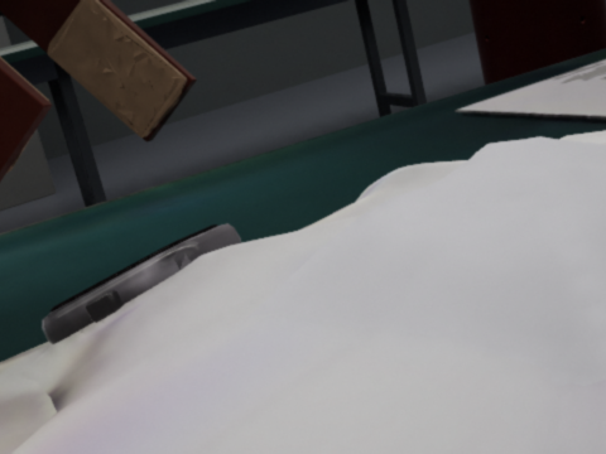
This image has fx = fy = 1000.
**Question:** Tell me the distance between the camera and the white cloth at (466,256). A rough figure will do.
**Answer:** 6 inches

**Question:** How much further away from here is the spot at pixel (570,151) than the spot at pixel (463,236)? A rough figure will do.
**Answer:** 1 inch

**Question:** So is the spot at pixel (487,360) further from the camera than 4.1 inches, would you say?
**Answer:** yes

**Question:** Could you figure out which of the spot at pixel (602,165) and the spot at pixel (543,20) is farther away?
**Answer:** the spot at pixel (543,20)

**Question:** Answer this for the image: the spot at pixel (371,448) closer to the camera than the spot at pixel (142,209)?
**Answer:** yes

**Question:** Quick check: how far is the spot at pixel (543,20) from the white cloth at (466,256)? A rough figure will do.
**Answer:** 25 inches

